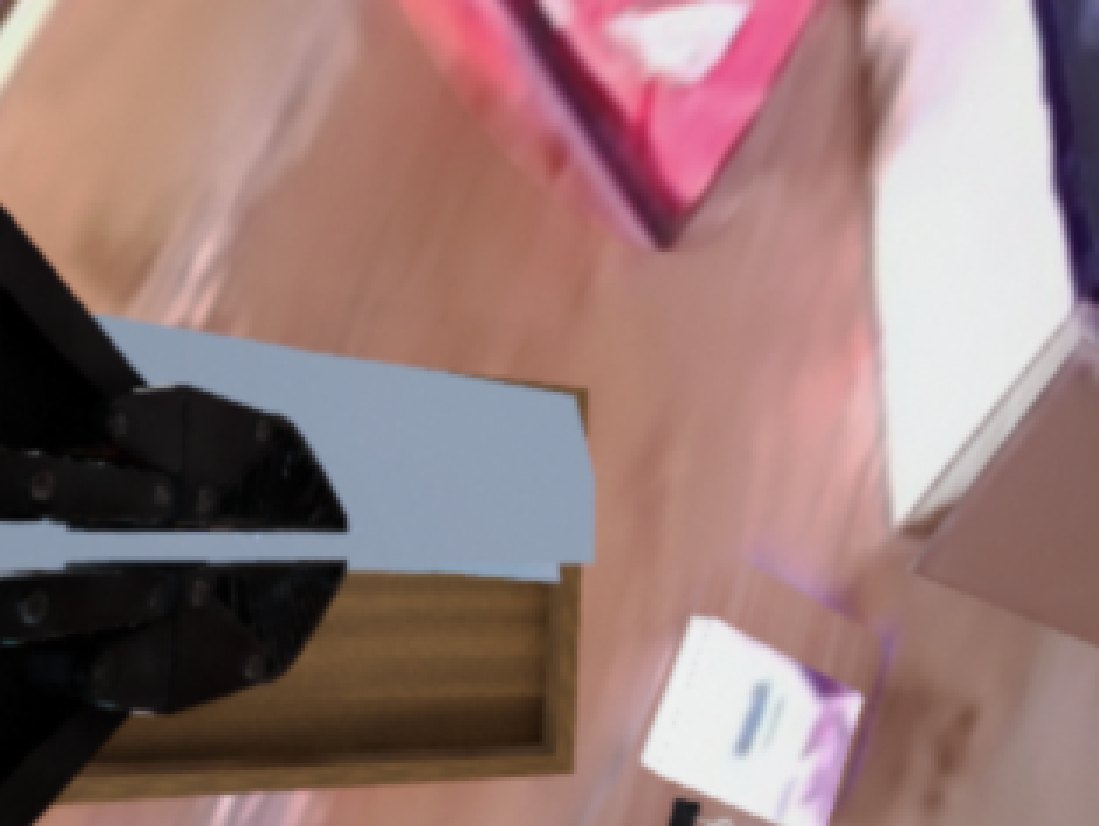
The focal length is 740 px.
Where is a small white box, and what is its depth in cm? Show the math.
Position in the image: (768, 729)
Opposite edges: (726, 801), (787, 655)
Span in pixels = √((787 − 726)² + (801 − 655)²) = 158 px
Actual span ≈ 7.2 cm
Depth = focal length × actual span ÷ span in pixels = 740 × 7.2 ÷ 158 = 33.7 cm
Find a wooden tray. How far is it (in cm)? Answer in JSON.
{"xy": [320, 768], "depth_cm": 26.9}
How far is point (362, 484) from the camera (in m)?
0.203
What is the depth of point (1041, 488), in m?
0.405
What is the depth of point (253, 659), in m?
0.146
